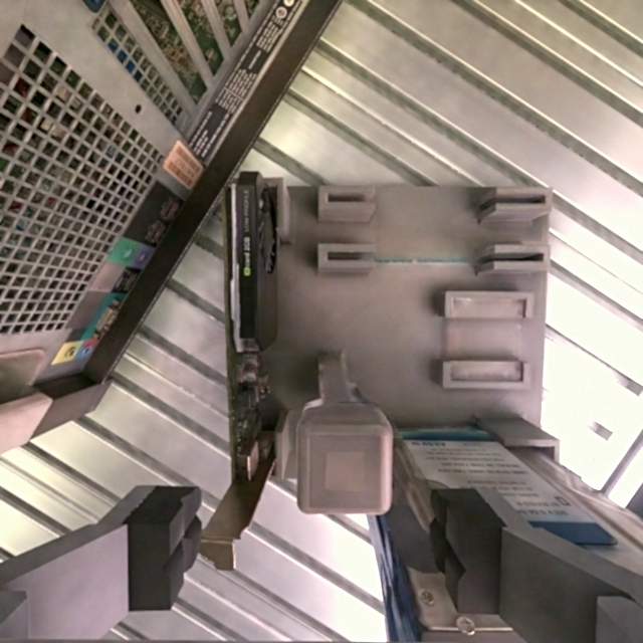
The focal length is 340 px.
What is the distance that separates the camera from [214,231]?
243mm

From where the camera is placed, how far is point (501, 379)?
9.01 inches

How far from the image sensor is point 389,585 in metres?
0.112

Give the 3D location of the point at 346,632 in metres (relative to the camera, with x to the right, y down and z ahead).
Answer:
(0.019, 0.235, 0.254)

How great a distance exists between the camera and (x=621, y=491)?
0.248 meters

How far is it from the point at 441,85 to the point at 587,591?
28.3cm

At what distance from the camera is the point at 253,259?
6.41 inches

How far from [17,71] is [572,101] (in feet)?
1.026

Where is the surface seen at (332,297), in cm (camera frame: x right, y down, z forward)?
(0.7, -1.7, 23.6)

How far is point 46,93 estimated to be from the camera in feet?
0.364

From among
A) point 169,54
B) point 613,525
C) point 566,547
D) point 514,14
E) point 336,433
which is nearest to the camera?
point 566,547

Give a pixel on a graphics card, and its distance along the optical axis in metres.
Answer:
(254, 250), 0.163 metres

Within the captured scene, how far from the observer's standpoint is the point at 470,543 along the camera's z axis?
66mm

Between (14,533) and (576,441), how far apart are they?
425 millimetres

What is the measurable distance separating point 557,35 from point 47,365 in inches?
15.62

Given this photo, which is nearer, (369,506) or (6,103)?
(369,506)

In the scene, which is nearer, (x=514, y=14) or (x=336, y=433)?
(x=336, y=433)

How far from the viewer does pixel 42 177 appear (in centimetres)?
12.6
